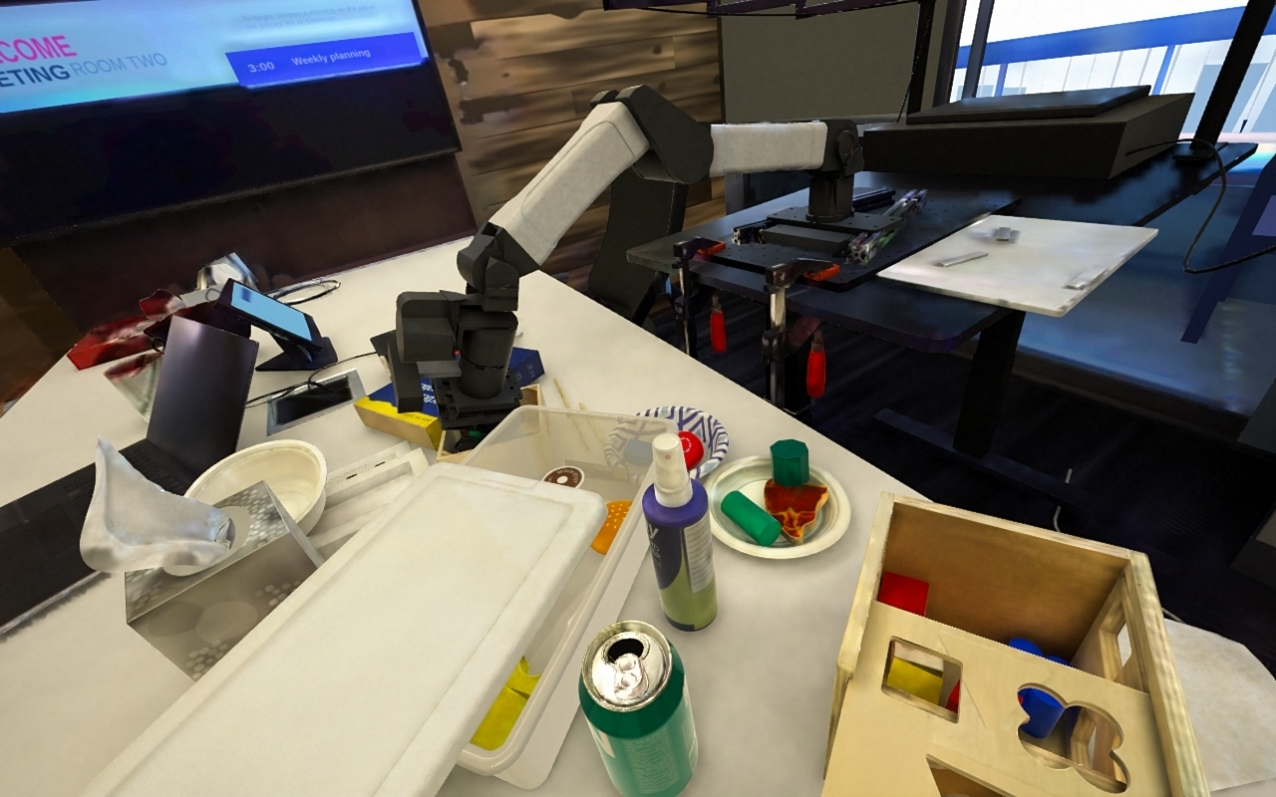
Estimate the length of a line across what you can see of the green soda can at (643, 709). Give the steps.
Physical span ~ 6.3 cm
Edge pixels: (586, 719), (689, 701)
Span in the image = sqrt((689 - 586)**2 + (719 - 701)**2) = 105 px
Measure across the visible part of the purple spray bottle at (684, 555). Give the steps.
Physical span ~ 4.8 cm
Edge pixels: (653, 560), (712, 552)
Span in the image = sqrt((712 - 653)**2 + (560 - 552)**2) = 60 px
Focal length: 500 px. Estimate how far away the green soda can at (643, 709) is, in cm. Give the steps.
Distance from the camera = focal length * physical span / span in the image = 500 * 6.3 / 105 = 30.0 cm
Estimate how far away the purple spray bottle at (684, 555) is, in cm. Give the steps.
Distance from the camera = focal length * physical span / span in the image = 500 * 4.8 / 60 = 40.0 cm
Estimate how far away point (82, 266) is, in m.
1.39
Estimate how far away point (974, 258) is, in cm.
63.3
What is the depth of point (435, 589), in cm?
35.6
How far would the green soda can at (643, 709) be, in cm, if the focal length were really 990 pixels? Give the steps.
Distance from the camera = focal length * physical span / span in the image = 990 * 6.3 / 105 = 59.4 cm
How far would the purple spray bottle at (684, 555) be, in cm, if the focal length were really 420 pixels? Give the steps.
Distance from the camera = focal length * physical span / span in the image = 420 * 4.8 / 60 = 33.6 cm
